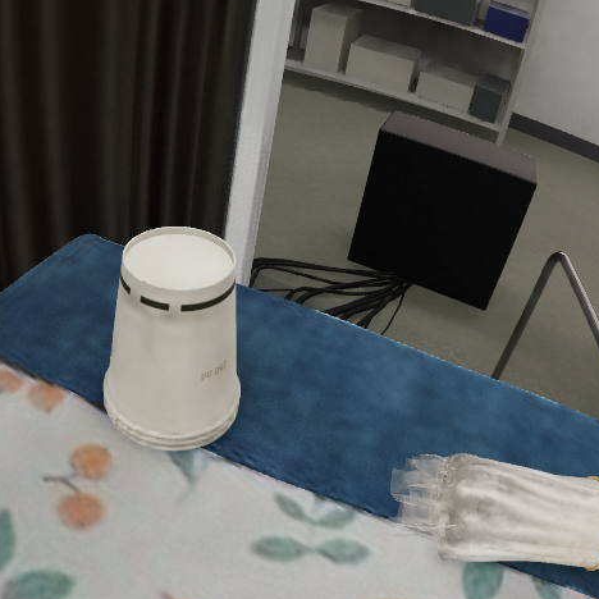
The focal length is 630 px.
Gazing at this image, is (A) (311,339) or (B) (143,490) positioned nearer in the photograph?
(B) (143,490)

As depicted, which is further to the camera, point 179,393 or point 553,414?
point 553,414

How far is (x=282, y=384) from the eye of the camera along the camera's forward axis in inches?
14.63

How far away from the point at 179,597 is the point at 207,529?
0.127 ft

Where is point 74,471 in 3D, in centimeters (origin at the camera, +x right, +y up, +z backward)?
(-11.3, -8.6, -29.5)

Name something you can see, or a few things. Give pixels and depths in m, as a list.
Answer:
- white cup (190,353): 0.286 m

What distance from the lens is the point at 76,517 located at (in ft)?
0.899

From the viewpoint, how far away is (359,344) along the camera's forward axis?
1.355 ft

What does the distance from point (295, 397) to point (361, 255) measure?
4.837ft

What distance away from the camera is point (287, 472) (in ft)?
1.051

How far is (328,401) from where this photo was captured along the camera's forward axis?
367 mm

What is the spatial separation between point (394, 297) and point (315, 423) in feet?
4.565

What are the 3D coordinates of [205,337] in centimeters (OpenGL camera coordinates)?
(-4.3, -1.7, -28.6)

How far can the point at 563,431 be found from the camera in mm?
382

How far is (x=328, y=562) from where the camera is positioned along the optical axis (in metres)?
0.277

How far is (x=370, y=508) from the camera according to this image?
0.311m

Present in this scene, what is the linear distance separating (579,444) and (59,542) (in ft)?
1.037
